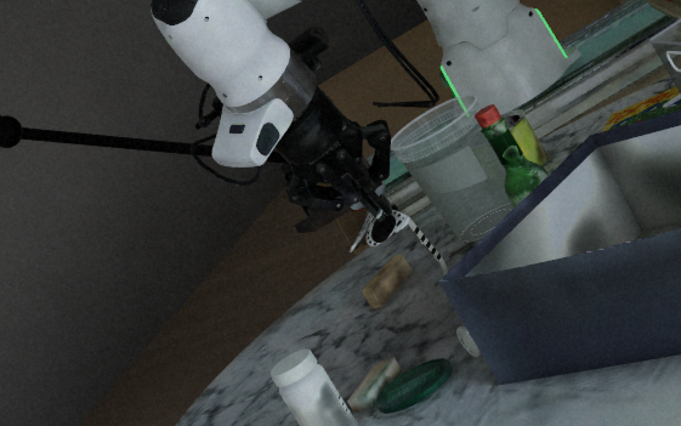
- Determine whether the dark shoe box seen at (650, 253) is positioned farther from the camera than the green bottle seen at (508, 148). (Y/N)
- N
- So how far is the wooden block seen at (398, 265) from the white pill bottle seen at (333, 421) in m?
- 0.41 meters
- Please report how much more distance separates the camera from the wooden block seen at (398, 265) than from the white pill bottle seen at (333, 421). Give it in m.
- 0.38 meters
